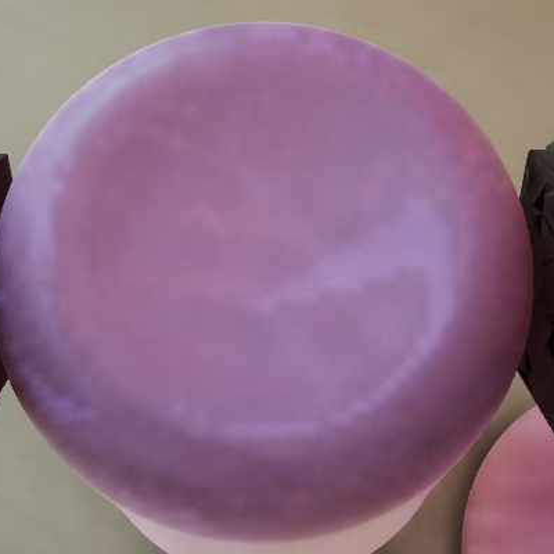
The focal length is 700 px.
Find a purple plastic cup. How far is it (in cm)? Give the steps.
Position in the image: (358, 261)
Edge pixels: (84, 481), (440, 84)
Size in the image = √((440 - 84)² + (481 - 84)²) = 533 px
Physical size ≈ 5.1 cm
Depth = focal length × physical size / size in the image = 700 × 5.1 / 533 = 6.7 cm
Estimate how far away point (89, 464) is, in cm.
6.1
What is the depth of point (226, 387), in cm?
6.1
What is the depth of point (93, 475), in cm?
6.2
